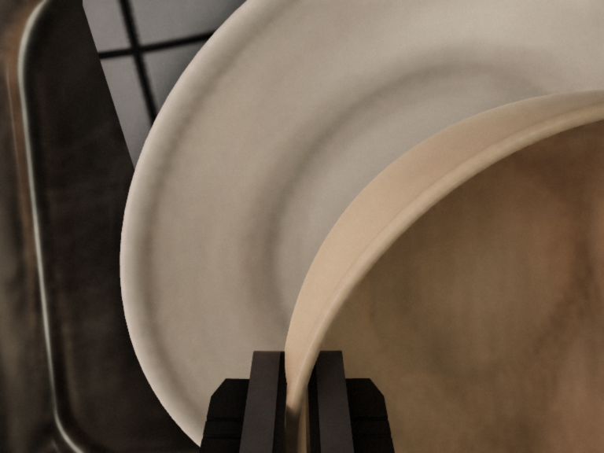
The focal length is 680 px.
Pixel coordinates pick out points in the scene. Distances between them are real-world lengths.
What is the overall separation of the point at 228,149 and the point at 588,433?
0.119 metres

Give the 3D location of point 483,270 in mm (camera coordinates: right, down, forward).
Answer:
(47, 11, 175)

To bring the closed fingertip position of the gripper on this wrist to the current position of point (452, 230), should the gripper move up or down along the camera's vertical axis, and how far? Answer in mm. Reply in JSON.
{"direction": "up", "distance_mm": 34}

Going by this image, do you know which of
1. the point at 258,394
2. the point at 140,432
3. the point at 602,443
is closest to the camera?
the point at 258,394

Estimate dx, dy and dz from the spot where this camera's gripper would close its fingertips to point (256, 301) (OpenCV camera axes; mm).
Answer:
(-12, -14, 61)

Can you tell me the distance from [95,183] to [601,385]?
5.61 inches

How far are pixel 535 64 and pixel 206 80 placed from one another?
0.284ft

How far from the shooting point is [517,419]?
0.601 feet

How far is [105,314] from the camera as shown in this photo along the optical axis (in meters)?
0.188

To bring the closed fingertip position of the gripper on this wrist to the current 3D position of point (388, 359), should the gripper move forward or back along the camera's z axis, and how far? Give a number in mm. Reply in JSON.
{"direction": "forward", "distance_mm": 50}

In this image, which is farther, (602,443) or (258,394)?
(602,443)

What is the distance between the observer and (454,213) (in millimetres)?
165

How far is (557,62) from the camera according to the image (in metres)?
0.176

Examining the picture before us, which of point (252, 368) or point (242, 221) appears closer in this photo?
point (252, 368)

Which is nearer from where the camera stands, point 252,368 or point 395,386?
point 252,368

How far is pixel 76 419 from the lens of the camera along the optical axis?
0.200m

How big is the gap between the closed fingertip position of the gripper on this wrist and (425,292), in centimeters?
6.0

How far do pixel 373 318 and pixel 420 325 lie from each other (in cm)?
1.4

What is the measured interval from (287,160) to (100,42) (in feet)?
0.173

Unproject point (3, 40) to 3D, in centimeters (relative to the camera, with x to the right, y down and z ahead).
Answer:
(-6.6, -4.1, 15.1)

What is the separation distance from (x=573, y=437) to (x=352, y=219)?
0.105 m

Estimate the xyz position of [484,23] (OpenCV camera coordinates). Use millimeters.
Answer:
(45, -50, 166)

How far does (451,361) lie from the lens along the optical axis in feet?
0.600

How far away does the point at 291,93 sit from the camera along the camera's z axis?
162 millimetres

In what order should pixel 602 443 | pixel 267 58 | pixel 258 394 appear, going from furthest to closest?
pixel 602 443 → pixel 267 58 → pixel 258 394

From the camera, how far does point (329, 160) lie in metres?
0.179

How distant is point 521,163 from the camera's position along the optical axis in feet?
0.526
